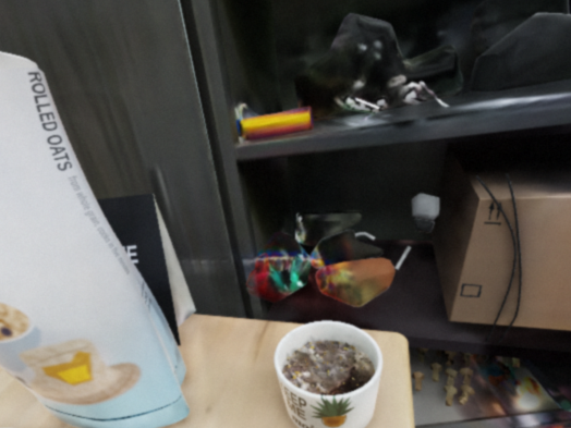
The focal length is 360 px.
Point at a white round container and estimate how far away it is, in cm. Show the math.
Position in the image: (352, 419)
Opposite edges: (279, 380), (379, 380)
Span in the image = 379 - 279 = 100 px
Actual span ≈ 7.0 cm
Distance from the camera = focal length × actual span / span in the image = 360 × 7.0 / 100 = 25.2 cm
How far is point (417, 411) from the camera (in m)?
0.759
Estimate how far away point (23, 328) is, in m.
0.224
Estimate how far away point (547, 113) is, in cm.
45.4
